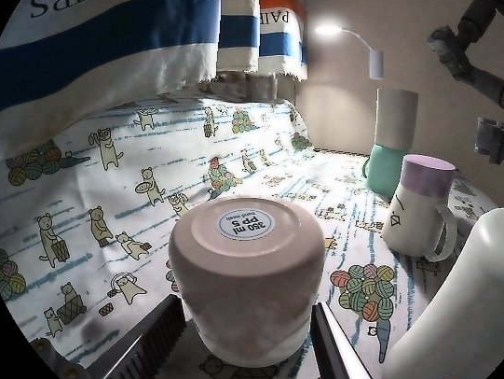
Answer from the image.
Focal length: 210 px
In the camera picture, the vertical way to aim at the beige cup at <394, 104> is up.
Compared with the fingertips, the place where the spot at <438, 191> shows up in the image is higher.
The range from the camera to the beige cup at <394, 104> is 0.297m.
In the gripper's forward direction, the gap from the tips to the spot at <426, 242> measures 0.079m.
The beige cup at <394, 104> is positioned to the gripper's right.
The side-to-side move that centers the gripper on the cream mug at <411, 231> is 0.163m to the right.
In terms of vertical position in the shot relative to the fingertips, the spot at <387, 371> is further down.
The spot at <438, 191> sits 0.202m from the gripper's fingertips.
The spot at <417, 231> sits 0.188m from the gripper's fingertips.
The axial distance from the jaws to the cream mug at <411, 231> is 0.086m.
